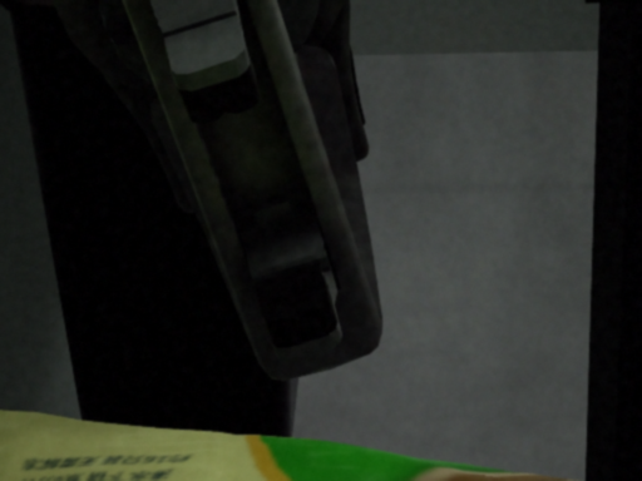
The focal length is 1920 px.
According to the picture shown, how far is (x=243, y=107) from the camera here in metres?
0.44

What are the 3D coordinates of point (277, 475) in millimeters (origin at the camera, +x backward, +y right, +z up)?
(-407, -9, -50)

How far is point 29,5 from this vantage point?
31.11 inches

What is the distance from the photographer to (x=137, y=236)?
0.86 metres

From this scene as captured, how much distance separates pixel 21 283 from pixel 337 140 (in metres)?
0.39

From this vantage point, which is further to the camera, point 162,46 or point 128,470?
point 162,46

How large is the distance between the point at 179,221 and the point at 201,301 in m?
0.04

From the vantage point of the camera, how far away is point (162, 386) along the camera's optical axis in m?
0.91

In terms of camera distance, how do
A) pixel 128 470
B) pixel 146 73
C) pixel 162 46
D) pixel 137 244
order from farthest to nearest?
pixel 137 244 → pixel 146 73 → pixel 162 46 → pixel 128 470

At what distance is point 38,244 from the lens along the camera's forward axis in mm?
975

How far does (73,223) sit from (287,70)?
382 millimetres

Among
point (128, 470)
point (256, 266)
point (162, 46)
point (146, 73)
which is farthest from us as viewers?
point (146, 73)

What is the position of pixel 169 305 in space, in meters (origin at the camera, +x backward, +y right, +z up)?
(-0.882, -0.069, -0.030)

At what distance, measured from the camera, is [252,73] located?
0.44 m

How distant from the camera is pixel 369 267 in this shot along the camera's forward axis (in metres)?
0.58

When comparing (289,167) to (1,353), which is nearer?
(289,167)

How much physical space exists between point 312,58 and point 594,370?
334mm

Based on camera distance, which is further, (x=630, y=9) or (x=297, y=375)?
(x=630, y=9)

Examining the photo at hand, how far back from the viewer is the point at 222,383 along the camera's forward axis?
0.91 meters

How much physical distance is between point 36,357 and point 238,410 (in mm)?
118

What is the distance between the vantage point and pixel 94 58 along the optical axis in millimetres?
568

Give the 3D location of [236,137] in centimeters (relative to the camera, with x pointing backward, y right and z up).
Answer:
(-51.2, -2.3, 2.7)

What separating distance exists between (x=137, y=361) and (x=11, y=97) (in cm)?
14.1
